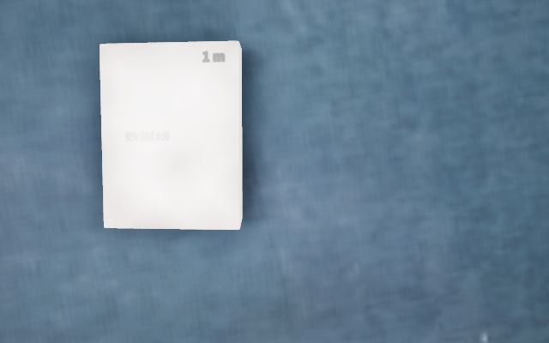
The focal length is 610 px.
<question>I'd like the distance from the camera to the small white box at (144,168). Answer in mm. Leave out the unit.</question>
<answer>241</answer>
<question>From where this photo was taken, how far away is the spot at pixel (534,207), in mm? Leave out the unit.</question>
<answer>271</answer>
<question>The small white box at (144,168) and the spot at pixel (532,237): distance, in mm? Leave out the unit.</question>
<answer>173</answer>
